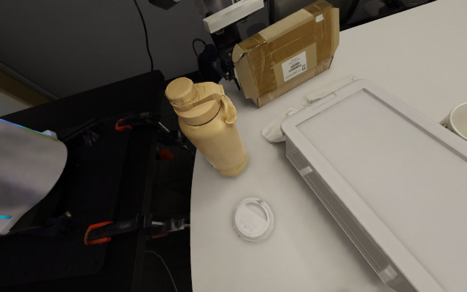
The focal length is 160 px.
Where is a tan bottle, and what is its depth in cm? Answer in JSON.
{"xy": [218, 138], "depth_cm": 25.6}
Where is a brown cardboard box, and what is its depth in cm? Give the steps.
Pixel: (281, 51)
Edges: (239, 80), (339, 26)
Apparent size = √((339 - 239)² + (80 - 26)²) = 114 px
Real size ≈ 30.9 cm
Distance = focal length · real size / apparent size = 160 · 30.9 / 114 = 43.4 cm
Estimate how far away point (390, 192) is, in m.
0.226
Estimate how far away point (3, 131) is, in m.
0.239
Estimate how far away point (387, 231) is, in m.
0.204
